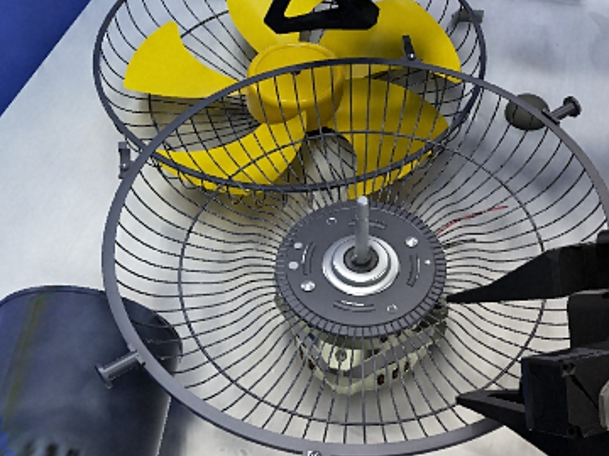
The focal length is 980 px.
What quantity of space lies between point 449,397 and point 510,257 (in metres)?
0.126

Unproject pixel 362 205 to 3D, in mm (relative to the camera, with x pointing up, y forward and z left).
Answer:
(13, 549, -33)

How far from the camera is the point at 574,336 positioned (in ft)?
1.255

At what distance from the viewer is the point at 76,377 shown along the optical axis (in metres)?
0.524

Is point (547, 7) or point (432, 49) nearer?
point (432, 49)

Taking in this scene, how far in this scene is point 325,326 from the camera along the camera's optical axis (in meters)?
0.569

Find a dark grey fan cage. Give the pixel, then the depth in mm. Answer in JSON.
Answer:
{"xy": [384, 293], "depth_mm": 583}

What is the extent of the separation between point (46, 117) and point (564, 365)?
0.585m

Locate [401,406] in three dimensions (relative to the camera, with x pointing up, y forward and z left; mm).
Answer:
(-115, 625, -62)

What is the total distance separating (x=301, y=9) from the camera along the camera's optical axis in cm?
83.5

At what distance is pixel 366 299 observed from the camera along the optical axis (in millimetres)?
580

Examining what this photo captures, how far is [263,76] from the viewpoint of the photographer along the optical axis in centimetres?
64.9

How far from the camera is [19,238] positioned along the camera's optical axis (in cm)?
72.3

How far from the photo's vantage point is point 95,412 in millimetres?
518

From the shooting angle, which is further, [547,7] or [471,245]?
[547,7]

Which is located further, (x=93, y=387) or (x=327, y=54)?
(x=327, y=54)

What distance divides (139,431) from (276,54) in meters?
0.354

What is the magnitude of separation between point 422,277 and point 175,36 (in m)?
0.341
